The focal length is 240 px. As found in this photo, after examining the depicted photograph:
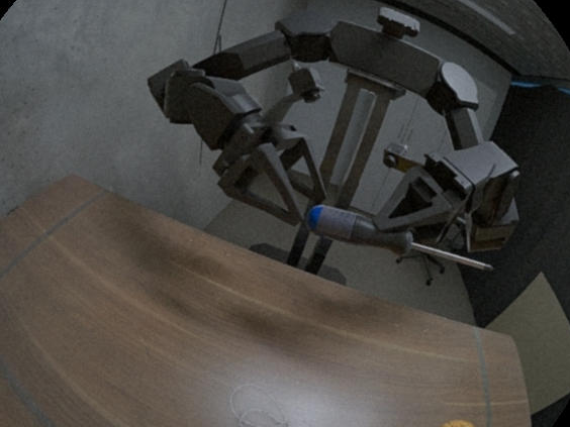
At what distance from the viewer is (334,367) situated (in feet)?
1.007

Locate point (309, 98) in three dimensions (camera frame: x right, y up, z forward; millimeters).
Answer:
(24, 110, 207)

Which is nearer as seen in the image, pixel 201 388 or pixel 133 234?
pixel 201 388

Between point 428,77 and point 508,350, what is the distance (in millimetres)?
753

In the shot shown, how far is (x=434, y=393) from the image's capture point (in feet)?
0.907

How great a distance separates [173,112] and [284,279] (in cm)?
34.3

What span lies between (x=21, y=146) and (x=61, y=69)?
0.240 metres

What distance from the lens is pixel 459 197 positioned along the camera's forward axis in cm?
19.7

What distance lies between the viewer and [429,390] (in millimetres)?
282

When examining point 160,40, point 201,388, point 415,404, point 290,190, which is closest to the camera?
point 290,190

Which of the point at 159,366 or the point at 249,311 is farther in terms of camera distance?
the point at 249,311

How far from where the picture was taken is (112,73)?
54.2 centimetres

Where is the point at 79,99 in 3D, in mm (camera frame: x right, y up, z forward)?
(-616, 361, 464)

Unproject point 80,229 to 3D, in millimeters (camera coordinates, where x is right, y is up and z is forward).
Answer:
(-453, -30, 384)

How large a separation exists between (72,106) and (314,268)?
42.52 inches

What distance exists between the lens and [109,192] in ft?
1.684

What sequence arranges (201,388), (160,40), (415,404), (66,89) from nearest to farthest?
1. (201,388)
2. (415,404)
3. (66,89)
4. (160,40)

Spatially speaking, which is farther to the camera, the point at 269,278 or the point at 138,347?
the point at 269,278

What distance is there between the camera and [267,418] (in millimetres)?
224

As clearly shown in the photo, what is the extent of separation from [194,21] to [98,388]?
1271 millimetres

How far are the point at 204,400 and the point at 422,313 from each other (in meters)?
0.466

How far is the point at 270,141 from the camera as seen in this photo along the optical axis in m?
0.236

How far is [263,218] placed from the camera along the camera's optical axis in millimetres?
2069
